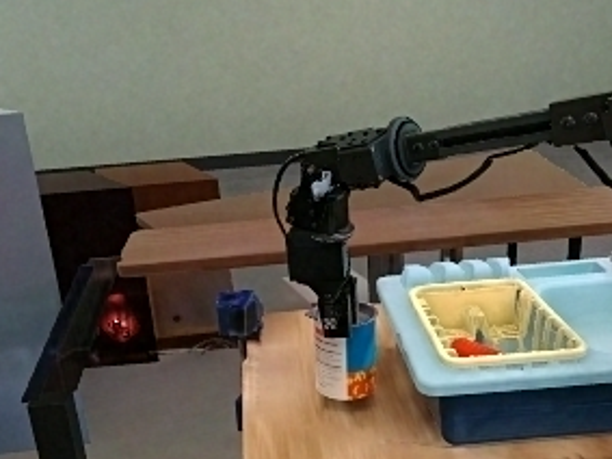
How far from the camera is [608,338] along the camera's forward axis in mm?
801

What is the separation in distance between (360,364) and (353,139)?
23.4cm

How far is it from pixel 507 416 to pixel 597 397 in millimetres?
82

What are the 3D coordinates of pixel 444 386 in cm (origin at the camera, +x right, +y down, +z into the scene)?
(11.8, 13.4, 62.0)

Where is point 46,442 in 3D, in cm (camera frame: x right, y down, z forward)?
(-48.6, 39.9, 133.2)

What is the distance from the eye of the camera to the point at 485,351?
2.336 feet

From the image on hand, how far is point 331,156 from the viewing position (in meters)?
0.597

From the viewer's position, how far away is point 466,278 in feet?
2.752

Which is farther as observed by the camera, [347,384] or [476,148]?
[347,384]

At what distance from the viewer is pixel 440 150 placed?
0.548 meters

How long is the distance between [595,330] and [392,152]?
40.1 centimetres

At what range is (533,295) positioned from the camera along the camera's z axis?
77.1 cm

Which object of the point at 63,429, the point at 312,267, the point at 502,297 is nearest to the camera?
the point at 312,267

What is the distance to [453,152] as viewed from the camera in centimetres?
54.2

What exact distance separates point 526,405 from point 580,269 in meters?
0.279

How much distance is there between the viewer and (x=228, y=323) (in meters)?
0.852

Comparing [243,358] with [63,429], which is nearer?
[243,358]
